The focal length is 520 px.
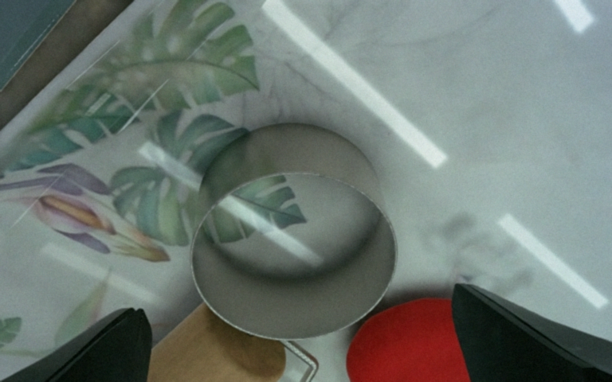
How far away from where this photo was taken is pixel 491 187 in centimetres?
19.9

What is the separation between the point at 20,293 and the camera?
0.686 feet

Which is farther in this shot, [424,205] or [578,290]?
[578,290]

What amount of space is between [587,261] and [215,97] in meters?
0.17

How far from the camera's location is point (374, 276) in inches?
7.38

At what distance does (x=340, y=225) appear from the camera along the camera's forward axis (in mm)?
203

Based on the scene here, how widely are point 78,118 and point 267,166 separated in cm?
6.4

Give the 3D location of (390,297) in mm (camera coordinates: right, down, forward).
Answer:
(36, 45, 222)

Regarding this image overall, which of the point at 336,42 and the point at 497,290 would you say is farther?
the point at 497,290

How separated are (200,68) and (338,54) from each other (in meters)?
0.04

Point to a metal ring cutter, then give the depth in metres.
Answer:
(260,150), 0.166 metres

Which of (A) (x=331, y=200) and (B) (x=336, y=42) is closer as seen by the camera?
(B) (x=336, y=42)

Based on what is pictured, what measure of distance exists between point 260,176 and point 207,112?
0.04 m

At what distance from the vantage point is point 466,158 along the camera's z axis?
192mm

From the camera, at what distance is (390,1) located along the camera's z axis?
0.536ft

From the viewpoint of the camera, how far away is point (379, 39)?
169 millimetres

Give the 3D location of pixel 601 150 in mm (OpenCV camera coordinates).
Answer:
(110, -15, 194)

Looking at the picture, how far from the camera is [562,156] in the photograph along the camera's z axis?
19.4 cm
